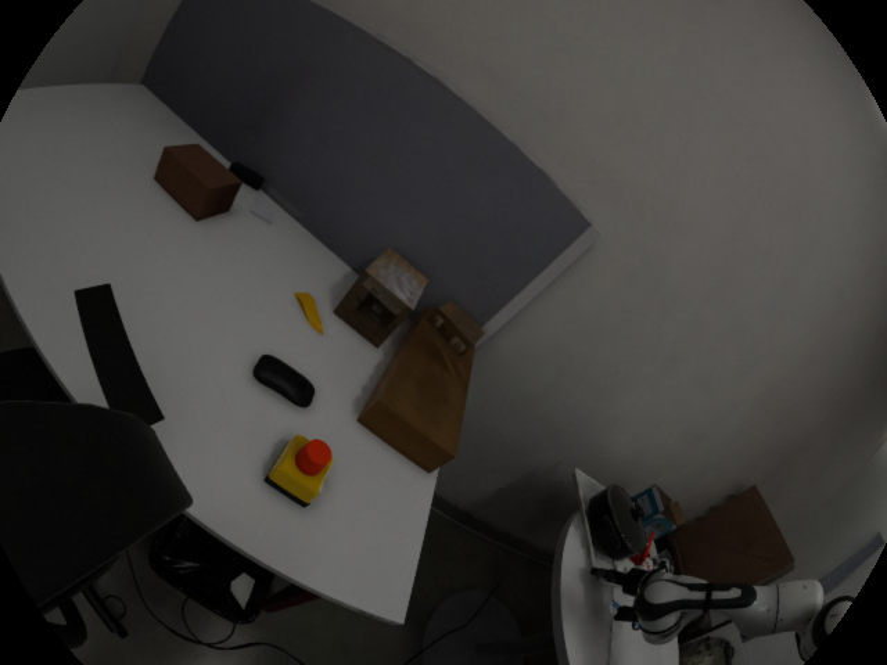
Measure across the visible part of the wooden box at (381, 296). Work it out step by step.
Actual size ~ 13.4 cm
Opposite edges: (359, 278), (406, 317)
Apparent size = sqrt((406 - 359)**2 + (317 - 278)**2) = 61 px
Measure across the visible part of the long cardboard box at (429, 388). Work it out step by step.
Actual size ~ 18.8 cm
Opposite edges: (388, 365), (464, 409)
Apparent size = sqrt((464 - 388)**2 + (409 - 365)**2) = 88 px
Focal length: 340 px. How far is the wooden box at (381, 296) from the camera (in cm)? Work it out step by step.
Depth = focal length * actual size / apparent size = 340 * 13.4 / 61 = 74.7 cm
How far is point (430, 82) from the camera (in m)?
0.68
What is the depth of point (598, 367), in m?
0.99
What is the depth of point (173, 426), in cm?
34.1
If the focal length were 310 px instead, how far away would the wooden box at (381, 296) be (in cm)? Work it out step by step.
Depth = focal length * actual size / apparent size = 310 * 13.4 / 61 = 68.1 cm
